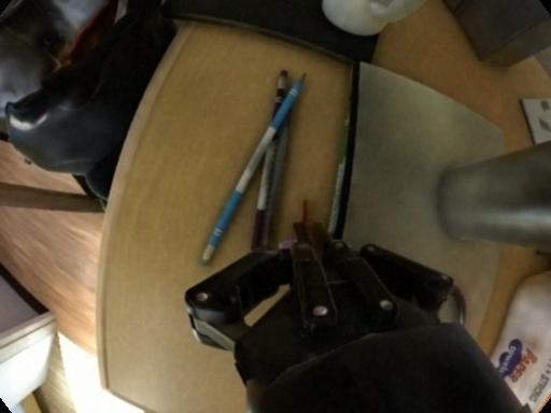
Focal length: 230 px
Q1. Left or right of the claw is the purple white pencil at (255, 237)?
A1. left

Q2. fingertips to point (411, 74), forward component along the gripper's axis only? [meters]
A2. 0.073 meters

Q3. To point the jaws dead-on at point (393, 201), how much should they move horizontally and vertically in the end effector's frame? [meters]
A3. 0.075 meters right, 0.022 meters up

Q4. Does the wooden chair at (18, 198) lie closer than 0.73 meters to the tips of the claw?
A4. yes

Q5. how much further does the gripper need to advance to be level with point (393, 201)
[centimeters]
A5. 0.7 centimeters

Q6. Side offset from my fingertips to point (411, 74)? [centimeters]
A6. 13.3 centimeters right

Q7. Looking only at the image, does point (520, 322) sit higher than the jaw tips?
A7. no

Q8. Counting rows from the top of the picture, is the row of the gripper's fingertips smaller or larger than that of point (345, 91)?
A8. larger

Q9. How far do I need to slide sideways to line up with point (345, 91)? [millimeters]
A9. 46 millimeters right

